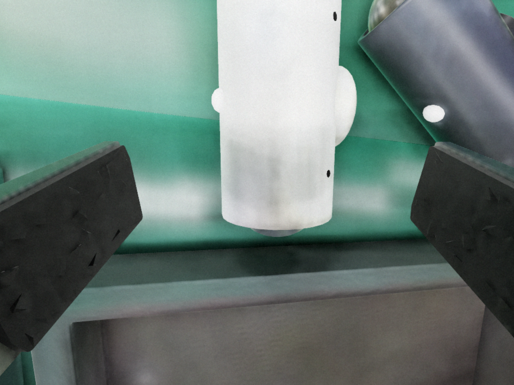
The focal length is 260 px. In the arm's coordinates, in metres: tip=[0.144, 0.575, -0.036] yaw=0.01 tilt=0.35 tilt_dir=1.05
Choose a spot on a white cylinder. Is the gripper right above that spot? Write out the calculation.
White cylinder: pixel (292, 67)
Spot straight below the gripper: (265, 176)
Offset right in the picture ≈ 0.009 m
Offset up in the picture ≈ 0.039 m
Picture right, in the arm's axes = (cos(yaw), sin(yaw)) = (cos(0.01), sin(0.01)) = (1.000, 0.010)
Picture up, in the arm's axes = (-sin(yaw), cos(yaw)) = (-0.010, 1.000)
Move = offset right · picture right + offset up · picture up = 0.009 · (1.000, 0.010) + 0.039 · (-0.010, 1.000) = (0.009, 0.039) m
Target = tip + move = (0.144, 0.575) + (0.009, 0.039) = (0.153, 0.614) m
Distance to move = √(0.009² + 0.039²) = 0.040 m
Lined up (within 0.02 m)? 0.040 ≥ 0.02, so no
